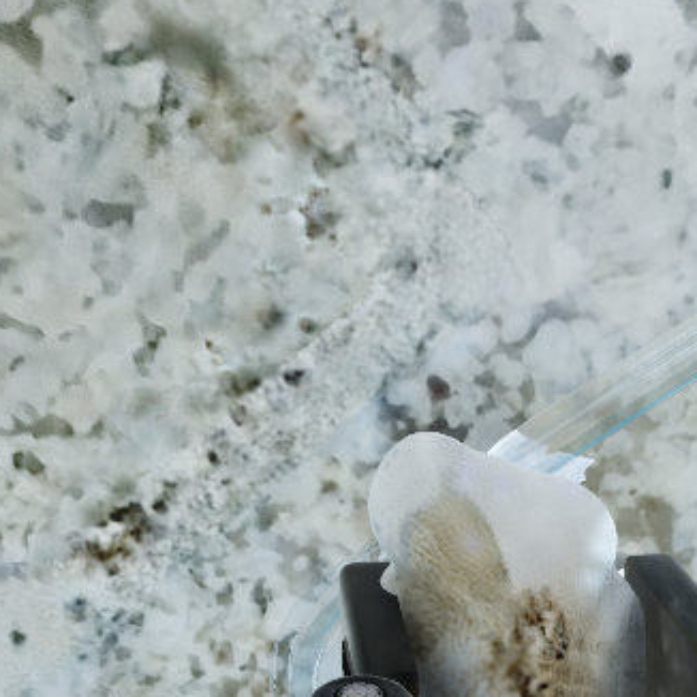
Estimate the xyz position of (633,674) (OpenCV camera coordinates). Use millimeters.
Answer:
(39, 45, 152)

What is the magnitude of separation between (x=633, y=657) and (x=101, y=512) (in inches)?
5.63

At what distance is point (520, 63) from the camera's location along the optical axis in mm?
242

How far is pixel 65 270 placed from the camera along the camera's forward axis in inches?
9.64

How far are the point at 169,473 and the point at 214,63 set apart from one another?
0.303 ft

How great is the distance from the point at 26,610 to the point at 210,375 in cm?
7.3

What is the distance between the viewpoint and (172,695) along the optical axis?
0.879ft

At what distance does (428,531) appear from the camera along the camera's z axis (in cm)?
14.2

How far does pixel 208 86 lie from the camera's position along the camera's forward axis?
239 millimetres

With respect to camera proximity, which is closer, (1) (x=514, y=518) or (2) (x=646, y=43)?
(1) (x=514, y=518)

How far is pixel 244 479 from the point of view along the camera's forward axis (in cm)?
25.8

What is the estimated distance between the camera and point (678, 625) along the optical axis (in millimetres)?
141

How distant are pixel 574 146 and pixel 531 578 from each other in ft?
0.432

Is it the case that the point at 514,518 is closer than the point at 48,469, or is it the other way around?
the point at 514,518

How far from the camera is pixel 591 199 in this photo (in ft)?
0.817

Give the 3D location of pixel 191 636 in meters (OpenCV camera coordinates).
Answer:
(-0.038, 0.070, 0.265)

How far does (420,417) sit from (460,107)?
0.229 ft

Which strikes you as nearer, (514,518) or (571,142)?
(514,518)

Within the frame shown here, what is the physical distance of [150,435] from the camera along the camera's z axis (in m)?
0.254

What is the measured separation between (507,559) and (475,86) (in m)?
0.132

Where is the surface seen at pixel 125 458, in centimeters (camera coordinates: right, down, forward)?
(-5.2, 2.6, 25.5)
